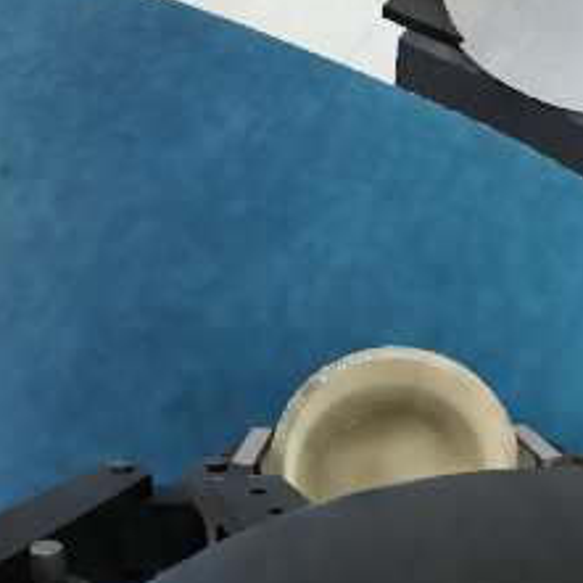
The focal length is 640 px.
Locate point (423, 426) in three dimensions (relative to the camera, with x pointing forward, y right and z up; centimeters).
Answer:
(17.4, 3.6, -3.8)

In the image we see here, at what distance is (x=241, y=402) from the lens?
22.3cm

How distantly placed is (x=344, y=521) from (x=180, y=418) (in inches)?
7.65

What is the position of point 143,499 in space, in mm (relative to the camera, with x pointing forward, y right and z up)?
(116, -29, -40)

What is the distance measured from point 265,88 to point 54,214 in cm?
11.2

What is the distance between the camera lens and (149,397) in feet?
0.744

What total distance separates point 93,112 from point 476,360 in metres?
0.207

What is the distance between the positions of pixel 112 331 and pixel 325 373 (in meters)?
0.117

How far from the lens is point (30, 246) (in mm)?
259

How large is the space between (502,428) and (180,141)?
0.194 metres

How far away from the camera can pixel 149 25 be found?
31.3 centimetres

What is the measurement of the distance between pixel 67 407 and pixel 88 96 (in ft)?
0.507

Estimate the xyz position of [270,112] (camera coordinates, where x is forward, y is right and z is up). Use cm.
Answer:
(27.9, -1.0, 8.0)

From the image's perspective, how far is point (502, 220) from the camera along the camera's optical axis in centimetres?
24.6

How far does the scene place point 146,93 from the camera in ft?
0.954

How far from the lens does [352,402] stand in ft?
0.570

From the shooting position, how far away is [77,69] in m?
0.303

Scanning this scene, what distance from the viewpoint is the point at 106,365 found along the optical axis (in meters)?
0.233
